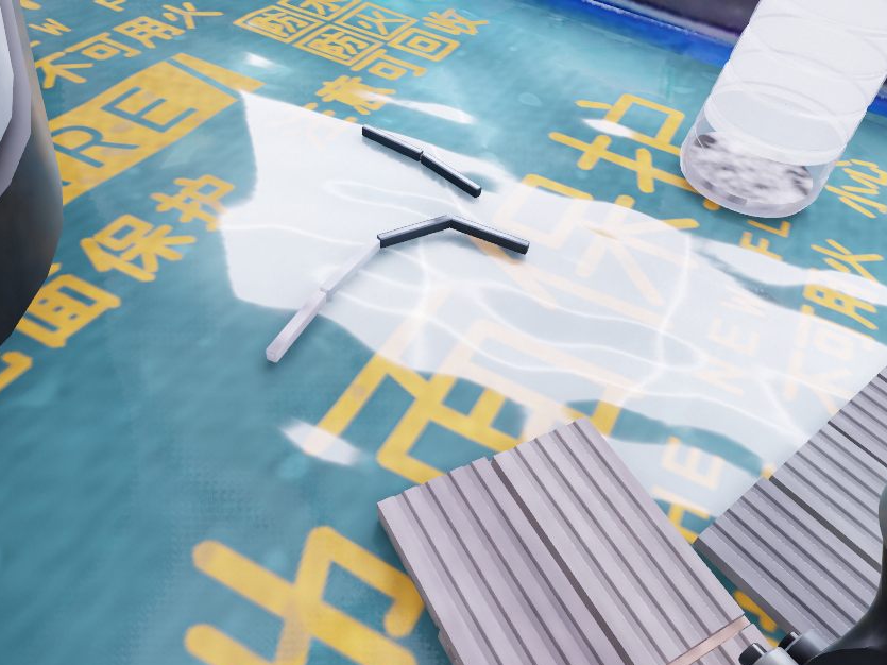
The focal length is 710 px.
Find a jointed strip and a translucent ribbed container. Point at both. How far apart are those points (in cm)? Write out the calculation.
Jointed strip: at (392, 239), depth ~ 37.6 cm
Translucent ribbed container: at (799, 95), depth ~ 37.0 cm
Offset across the image ~ 22.5 cm
Depth offset = 37.6 - 37.0 = 0.6 cm
Total distance = sqrt(offset across the image**2 + depth offset**2) = sqrt(22.5**2 + 0.6**2) = 22.5 cm
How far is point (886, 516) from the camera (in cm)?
12.5
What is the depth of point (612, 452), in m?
0.289
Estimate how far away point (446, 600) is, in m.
0.238
